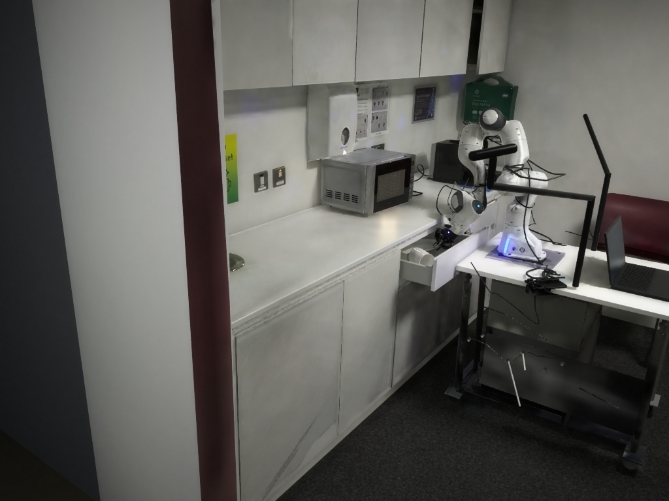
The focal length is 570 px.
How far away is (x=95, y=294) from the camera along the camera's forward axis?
1.81m

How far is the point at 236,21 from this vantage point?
182.5 centimetres

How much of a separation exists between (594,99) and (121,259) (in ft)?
10.24

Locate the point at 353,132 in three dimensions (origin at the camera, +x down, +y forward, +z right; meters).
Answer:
(-0.582, 2.820, 0.095)

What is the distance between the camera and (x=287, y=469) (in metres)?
2.15

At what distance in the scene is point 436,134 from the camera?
3883 mm

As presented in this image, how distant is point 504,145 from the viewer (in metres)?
1.76

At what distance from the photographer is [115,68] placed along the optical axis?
1459 mm

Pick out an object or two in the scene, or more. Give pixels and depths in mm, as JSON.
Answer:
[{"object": "laptop", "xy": [632, 280], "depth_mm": 2441}, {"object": "wall cabinet door", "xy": [498, 15], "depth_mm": 3480}, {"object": "cupboard door", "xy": [372, 323], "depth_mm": 2460}, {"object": "silver microwave", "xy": [366, 186], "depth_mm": 2723}]

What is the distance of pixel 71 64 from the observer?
156.4 centimetres

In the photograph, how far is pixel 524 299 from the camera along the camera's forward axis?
2553mm

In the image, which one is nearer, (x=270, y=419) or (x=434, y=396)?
(x=270, y=419)

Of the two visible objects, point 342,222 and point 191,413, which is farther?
point 342,222

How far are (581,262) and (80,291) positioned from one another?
1.90 m

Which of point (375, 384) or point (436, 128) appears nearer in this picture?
point (375, 384)

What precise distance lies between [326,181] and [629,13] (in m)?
2.13

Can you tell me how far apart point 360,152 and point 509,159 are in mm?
765

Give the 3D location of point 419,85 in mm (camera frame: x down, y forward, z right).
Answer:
(-1020, 3539, 525)
